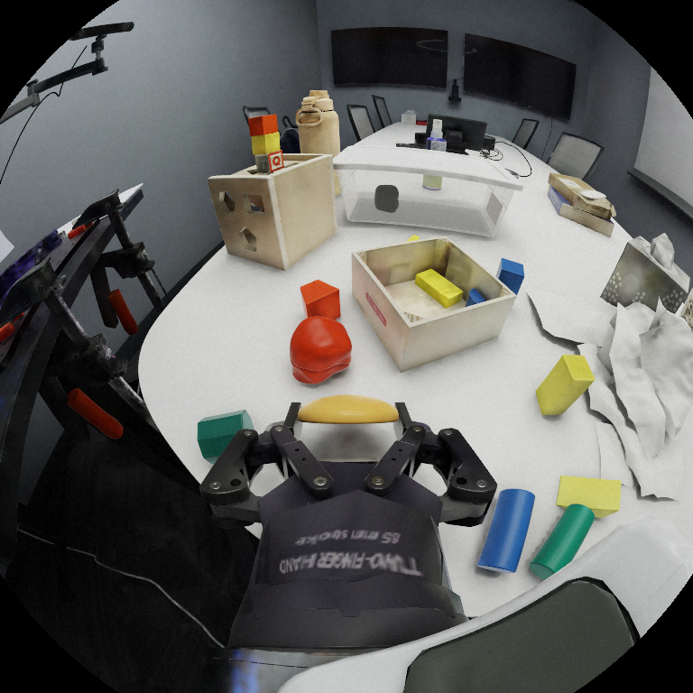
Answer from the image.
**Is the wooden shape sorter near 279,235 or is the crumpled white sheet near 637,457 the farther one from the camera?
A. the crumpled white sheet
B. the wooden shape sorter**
B.

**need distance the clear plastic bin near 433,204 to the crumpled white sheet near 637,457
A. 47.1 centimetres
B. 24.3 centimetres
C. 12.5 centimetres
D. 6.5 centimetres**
A.

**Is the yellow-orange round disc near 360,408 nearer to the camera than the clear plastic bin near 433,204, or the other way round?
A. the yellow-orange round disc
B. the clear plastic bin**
A.

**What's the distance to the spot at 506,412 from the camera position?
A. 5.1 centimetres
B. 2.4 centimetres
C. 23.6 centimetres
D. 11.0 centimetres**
C.

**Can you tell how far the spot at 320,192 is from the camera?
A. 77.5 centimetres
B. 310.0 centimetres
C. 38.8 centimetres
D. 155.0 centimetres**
C.

